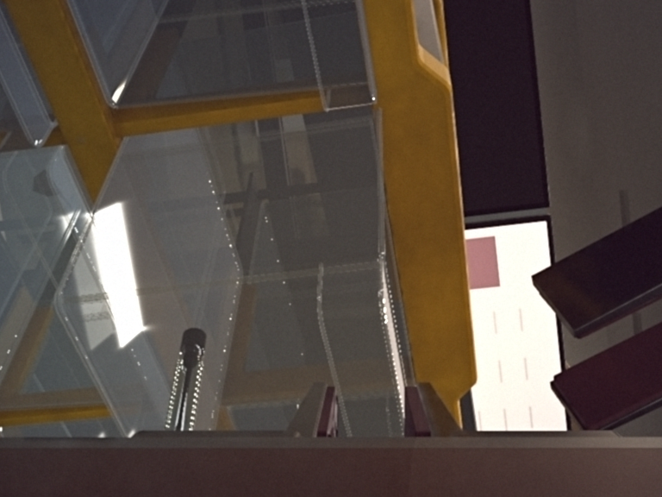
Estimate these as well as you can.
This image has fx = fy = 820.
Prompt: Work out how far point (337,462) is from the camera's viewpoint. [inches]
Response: 3.8

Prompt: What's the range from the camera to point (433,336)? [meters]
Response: 0.286

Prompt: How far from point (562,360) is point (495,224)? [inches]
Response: 13.0

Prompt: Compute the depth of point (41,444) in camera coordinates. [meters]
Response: 0.104

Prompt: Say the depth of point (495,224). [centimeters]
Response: 174.0

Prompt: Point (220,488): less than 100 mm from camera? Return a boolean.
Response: True

